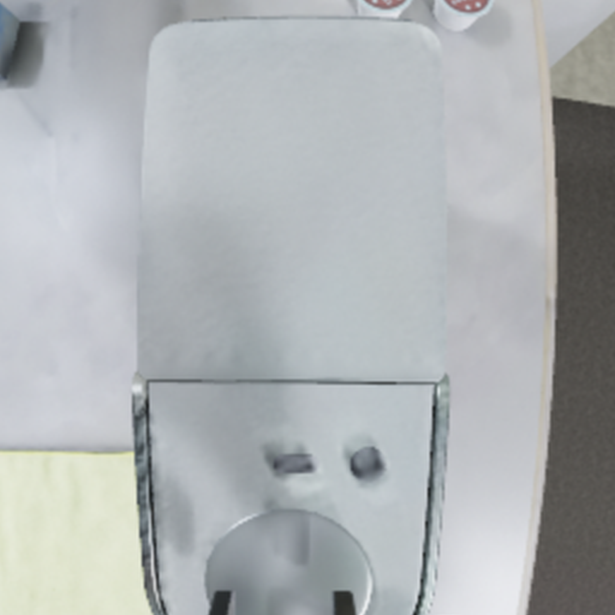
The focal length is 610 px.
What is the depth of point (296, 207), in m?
0.201
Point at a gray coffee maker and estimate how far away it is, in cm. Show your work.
Position in the image: (270, 145)
Edge pixels: (136, 327), (446, 327)
Apparent span = 446 - 136 = 310 px
Physical span: about 10.8 cm
Distance = focal length * physical span / apparent span = 610 * 10.8 / 310 = 21.3 cm
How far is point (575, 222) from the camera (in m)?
1.204
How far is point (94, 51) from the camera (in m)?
0.469
